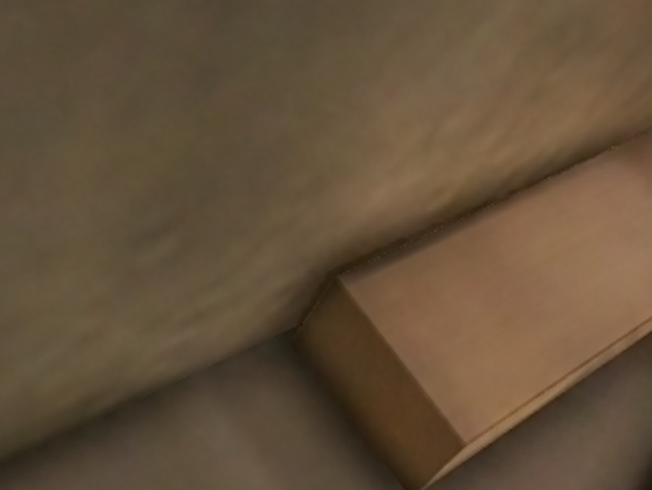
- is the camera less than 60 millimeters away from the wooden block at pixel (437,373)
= Nope
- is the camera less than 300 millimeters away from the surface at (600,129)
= Yep
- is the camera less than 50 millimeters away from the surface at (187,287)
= Nope
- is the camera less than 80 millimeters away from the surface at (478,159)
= Nope
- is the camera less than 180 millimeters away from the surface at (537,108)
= Yep
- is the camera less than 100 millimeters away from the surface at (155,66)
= Yep
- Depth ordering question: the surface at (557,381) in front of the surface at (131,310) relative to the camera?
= Nope
